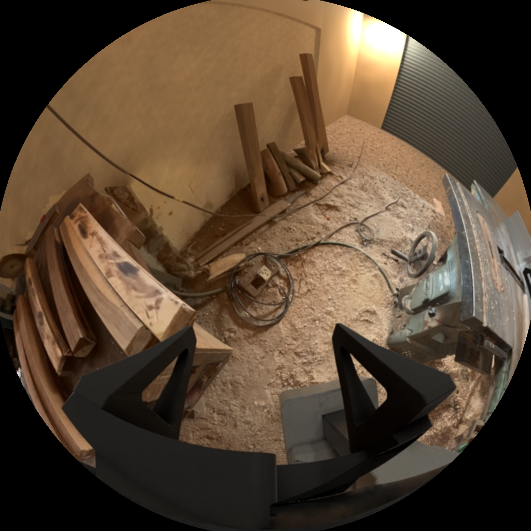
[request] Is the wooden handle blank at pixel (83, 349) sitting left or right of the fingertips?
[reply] left
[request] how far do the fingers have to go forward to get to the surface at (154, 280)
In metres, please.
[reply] 0.091m
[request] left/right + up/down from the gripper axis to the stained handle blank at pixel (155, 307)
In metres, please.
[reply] left 0.123m, then down 0.034m
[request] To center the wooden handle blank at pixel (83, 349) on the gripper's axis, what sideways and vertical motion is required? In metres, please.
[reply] left 0.288m, then down 0.110m
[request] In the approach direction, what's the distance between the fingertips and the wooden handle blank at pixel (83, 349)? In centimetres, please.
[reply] 2.1cm
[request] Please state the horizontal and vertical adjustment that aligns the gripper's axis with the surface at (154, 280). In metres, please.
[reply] left 0.134m, then down 0.014m
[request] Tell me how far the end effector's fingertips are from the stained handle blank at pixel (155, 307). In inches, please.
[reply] 5.6in
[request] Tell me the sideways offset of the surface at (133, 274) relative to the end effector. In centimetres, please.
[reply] left 17.0cm
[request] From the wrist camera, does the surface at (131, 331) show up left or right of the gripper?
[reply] left
